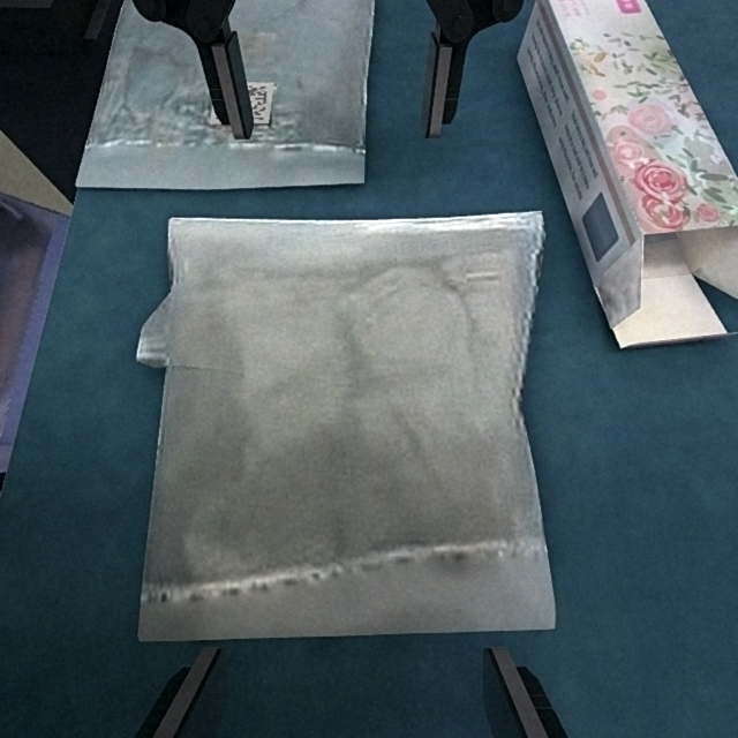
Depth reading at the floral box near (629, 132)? 207 mm
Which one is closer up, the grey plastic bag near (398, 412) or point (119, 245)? the grey plastic bag near (398, 412)
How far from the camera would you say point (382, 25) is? 300 mm
